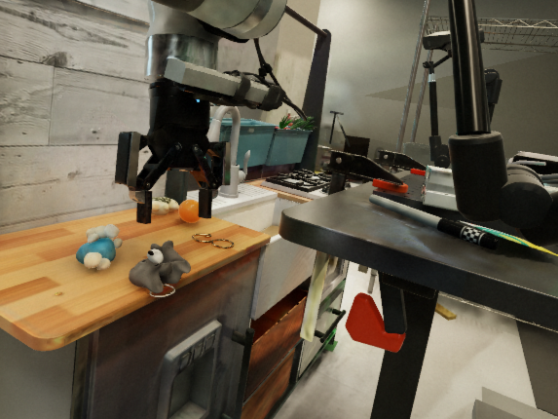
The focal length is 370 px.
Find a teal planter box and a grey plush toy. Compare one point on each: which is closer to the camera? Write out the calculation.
Teal planter box: at (280, 154), depth ≈ 117.6 cm
Grey plush toy: at (162, 260), depth ≈ 42.7 cm
Comparison: 42.7 < 117.6
Answer: grey plush toy
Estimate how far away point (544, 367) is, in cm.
142.4
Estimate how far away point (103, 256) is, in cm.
45.4
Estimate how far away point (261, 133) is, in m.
1.030
